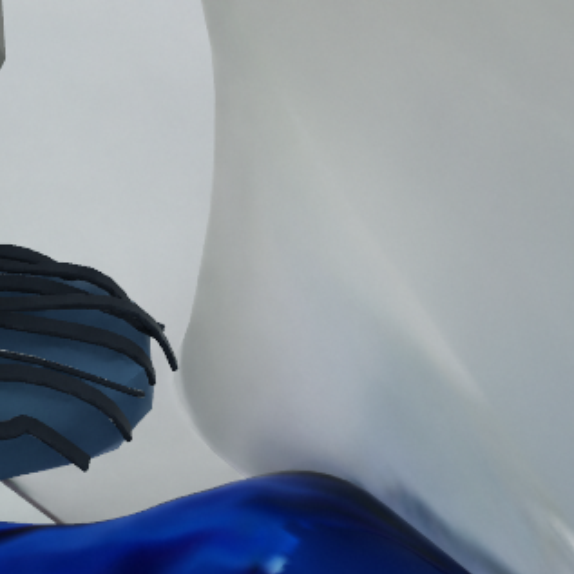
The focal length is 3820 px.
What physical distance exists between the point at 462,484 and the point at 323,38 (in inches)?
4.10

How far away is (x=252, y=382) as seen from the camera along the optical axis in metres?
0.87

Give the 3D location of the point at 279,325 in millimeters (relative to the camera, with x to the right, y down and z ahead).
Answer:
(-2, 9, 856)

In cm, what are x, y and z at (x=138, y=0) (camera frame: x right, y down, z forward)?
(-3.9, -7.5, 100.7)

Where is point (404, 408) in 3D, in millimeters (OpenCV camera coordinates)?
(26, 26, 836)

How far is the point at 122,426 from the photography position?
77.7cm

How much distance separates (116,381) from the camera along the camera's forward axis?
2.556ft

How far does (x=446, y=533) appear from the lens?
84.0 cm

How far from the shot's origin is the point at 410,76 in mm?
788

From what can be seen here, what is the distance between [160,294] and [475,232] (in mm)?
145

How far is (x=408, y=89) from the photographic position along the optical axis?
79.0cm

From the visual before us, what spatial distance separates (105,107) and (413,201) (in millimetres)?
186

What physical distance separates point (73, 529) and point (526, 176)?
0.440ft

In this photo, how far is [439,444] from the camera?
833mm

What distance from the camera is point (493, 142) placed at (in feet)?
2.55

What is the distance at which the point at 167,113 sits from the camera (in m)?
0.97
